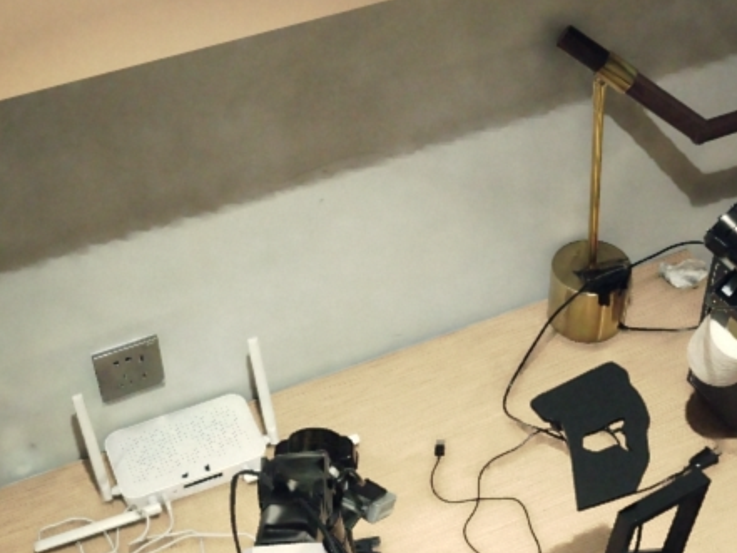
Exceeds 0.05 m in width: the dark wall socket plate? Answer yes or no.
Yes.
